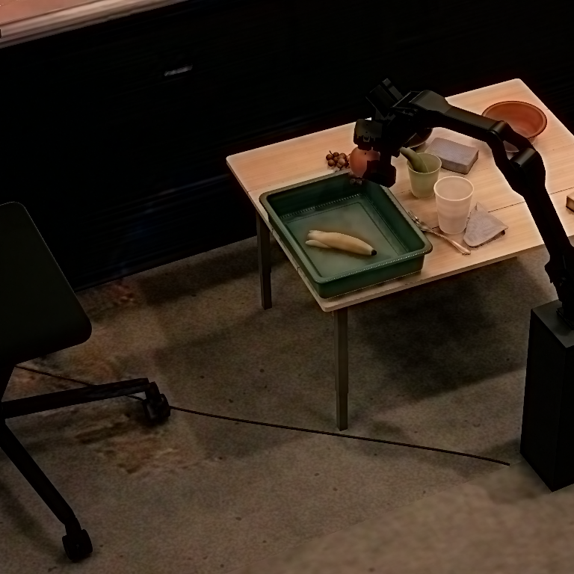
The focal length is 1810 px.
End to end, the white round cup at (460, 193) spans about 0.4 ft.
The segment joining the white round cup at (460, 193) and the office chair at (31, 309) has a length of 3.2 ft.
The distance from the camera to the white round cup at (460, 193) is 13.4 ft.
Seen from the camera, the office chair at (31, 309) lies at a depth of 12.5 ft.
